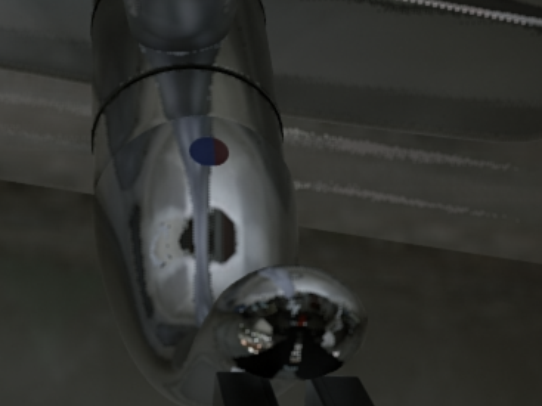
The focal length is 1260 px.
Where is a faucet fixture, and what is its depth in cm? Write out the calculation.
Position in the image: (185, 244)
Endpoints: (113, 320), (298, 219)
Size in the image = sqrt((298 - 113)^2 + (320 - 219)^2) = 211 px
Real size: about 4.4 cm
Distance from the camera = focal length * real size / size in the image = 1260 * 4.4 / 211 = 26.3 cm
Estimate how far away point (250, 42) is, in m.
0.30
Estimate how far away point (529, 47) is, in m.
0.34
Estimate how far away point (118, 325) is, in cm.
25.0
